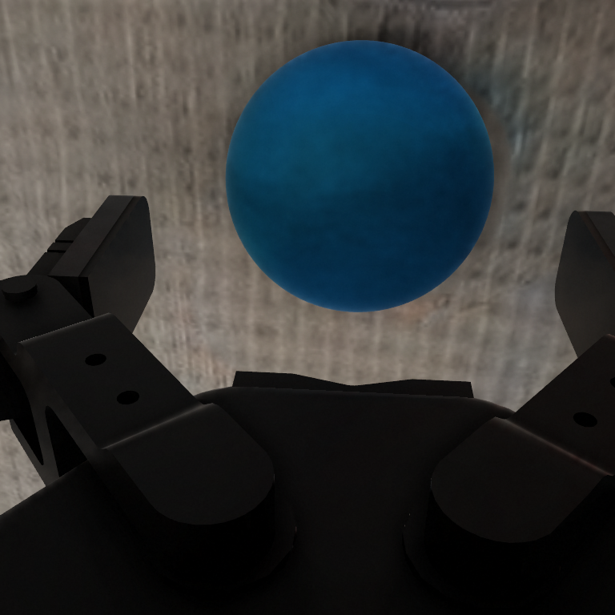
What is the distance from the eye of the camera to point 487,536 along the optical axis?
62mm

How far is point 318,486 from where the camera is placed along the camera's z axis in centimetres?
7.8

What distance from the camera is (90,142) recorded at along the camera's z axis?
0.21 m

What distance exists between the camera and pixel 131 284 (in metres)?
0.14

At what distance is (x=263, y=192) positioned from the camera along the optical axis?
0.510 feet

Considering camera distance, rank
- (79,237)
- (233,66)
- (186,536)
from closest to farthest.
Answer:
(186,536) < (79,237) < (233,66)

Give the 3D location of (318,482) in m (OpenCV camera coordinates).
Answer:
(0.001, 0.019, 0.079)

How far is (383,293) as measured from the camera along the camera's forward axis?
16.3cm

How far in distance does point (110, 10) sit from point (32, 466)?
6.74 inches

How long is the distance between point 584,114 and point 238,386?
0.469 feet

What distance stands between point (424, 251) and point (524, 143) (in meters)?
0.06

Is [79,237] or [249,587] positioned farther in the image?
[79,237]

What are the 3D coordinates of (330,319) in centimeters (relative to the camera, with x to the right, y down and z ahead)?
(0.7, 0.4, 23.4)

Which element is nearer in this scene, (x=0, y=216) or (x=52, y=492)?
(x=52, y=492)

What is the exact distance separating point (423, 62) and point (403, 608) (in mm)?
124

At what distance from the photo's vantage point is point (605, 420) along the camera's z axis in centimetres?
7.9

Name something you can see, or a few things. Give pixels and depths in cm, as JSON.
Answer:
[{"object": "blue ball", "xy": [360, 146], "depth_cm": 14.6}]

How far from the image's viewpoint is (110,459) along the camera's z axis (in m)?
0.07
